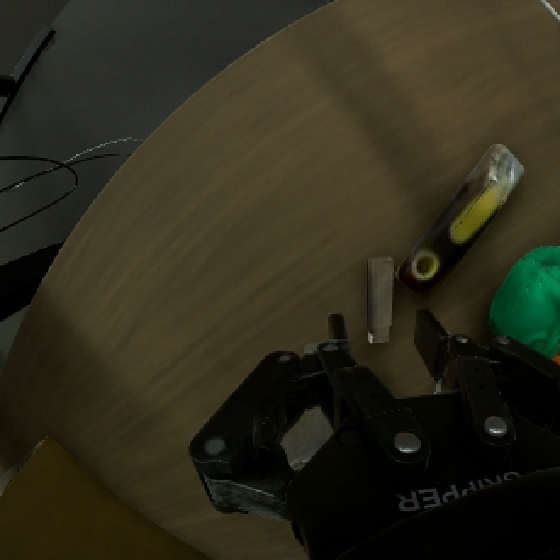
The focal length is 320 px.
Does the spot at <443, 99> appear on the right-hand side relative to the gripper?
Yes.
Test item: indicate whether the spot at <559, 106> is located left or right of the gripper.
Right.
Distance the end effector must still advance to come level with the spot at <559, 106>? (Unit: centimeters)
2.1 cm.
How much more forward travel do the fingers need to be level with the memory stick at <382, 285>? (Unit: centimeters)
1.6 cm.
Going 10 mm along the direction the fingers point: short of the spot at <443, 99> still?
Yes.
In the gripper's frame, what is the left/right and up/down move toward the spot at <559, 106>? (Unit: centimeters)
Right 12.6 cm, up 14.9 cm.
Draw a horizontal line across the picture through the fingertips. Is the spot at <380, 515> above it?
No.
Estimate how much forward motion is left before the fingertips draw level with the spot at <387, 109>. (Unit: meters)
0.023 m.
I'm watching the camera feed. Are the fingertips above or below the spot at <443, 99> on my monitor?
Below.
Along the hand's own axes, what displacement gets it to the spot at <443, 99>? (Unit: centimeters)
Right 3.8 cm, up 13.0 cm, forward 2.2 cm.
